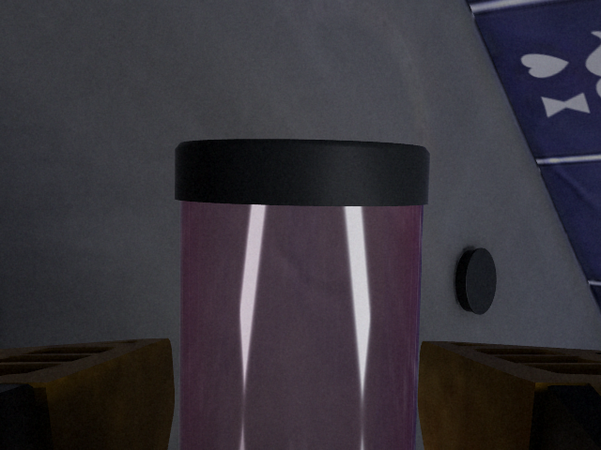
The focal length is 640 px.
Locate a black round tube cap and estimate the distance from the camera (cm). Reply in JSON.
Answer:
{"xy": [484, 277], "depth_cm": 40.2}

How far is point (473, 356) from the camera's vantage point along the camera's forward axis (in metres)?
0.083

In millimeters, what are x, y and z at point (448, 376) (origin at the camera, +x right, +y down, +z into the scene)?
(22, 22, 94)

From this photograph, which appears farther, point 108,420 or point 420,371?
point 420,371

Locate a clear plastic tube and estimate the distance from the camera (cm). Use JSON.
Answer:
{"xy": [341, 275], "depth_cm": 8.9}

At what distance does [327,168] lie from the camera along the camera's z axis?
86mm

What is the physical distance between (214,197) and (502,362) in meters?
0.044

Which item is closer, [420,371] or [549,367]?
[549,367]

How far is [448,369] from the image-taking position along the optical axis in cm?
9.4

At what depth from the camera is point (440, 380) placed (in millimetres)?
100

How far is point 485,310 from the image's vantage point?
403mm

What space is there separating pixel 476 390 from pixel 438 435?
0.029 metres

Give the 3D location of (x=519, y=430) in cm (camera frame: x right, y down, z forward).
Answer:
(2.1, 2.0, 6.1)

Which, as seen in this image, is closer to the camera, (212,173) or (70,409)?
(70,409)

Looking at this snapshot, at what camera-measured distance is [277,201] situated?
0.087 m

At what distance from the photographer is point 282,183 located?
0.086 metres

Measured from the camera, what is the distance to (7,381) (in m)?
0.059

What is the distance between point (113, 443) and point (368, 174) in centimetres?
4.8
